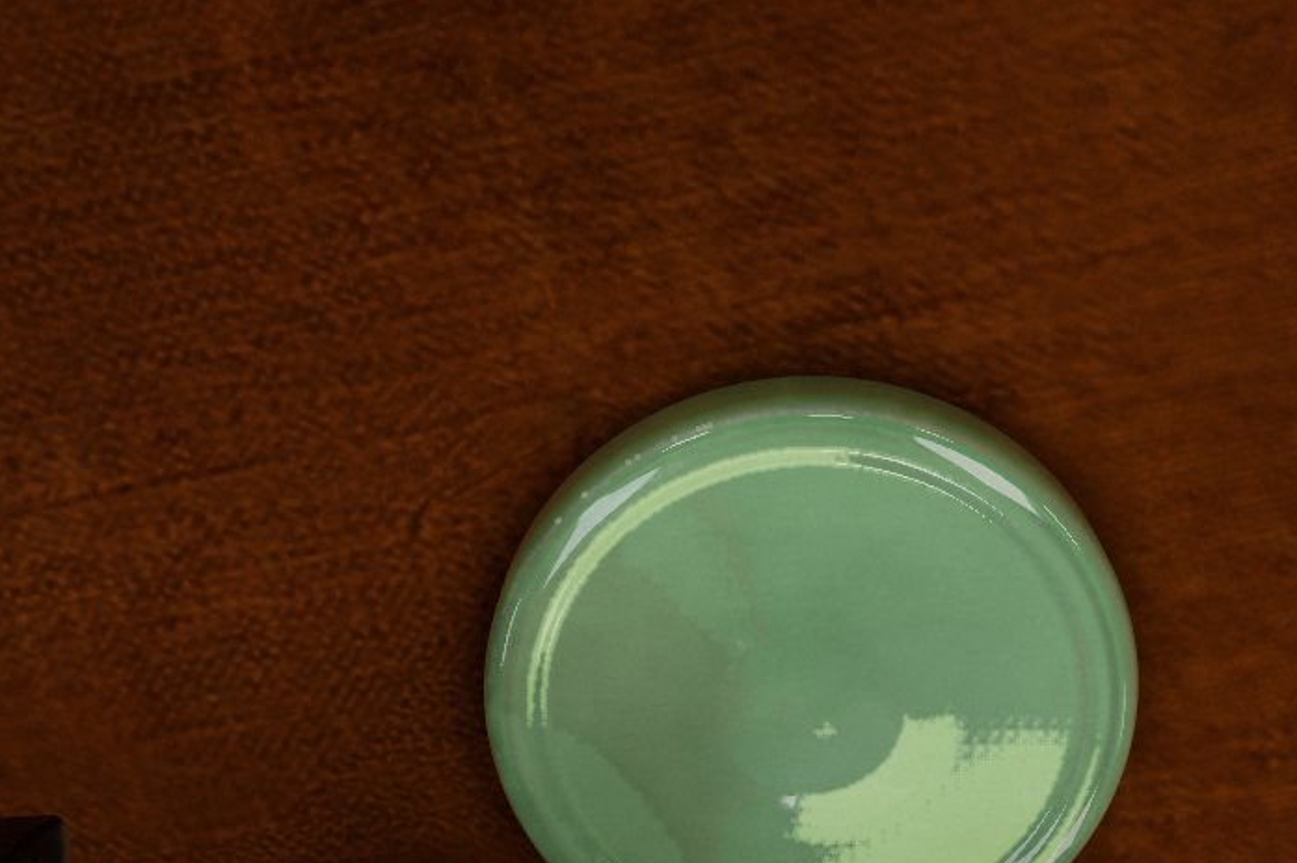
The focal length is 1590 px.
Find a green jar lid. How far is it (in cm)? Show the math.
Position in the image: (793, 700)
Edges: (484, 677), (1138, 677)
Span in pixels = 1138 - 484 = 654 px
Physical span ~ 8.4 cm
Distance = focal length * physical span / span in pixels = 1590 * 8.4 / 654 = 20.4 cm
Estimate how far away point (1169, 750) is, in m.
0.219
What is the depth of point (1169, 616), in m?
0.212
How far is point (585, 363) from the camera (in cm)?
20.2
